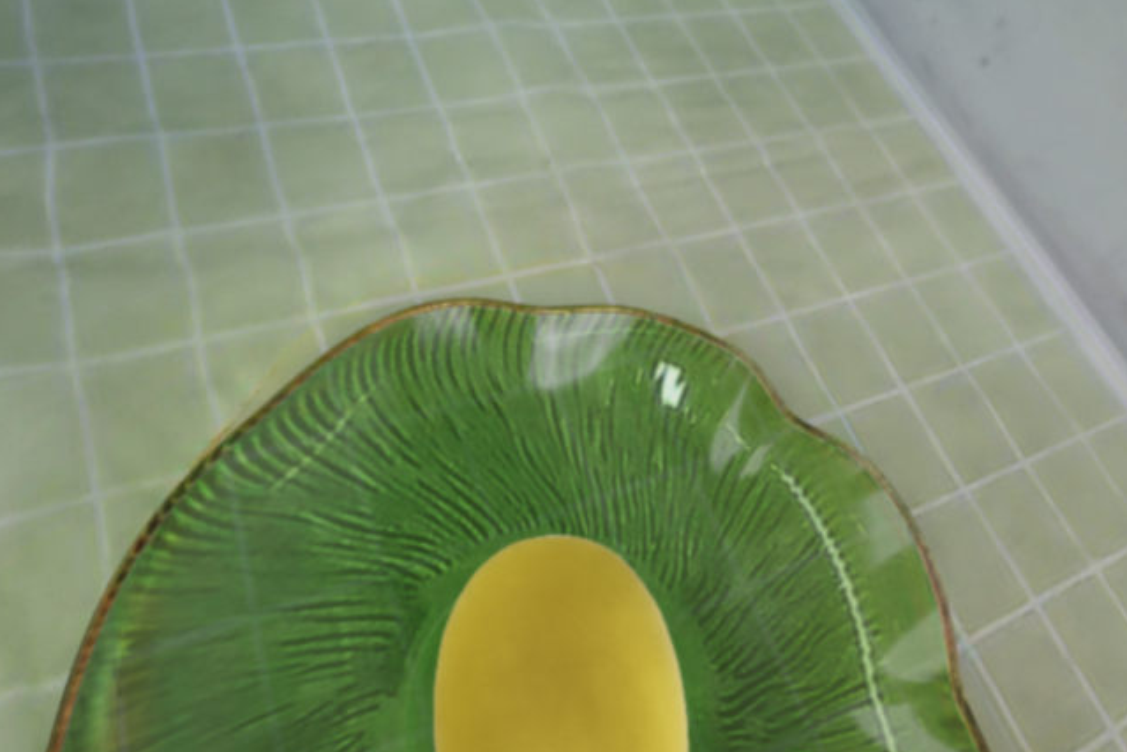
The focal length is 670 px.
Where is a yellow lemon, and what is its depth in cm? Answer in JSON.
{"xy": [577, 629], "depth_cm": 15.0}
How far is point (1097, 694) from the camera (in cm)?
23.9
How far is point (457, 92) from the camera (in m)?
0.299
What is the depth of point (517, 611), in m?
0.154
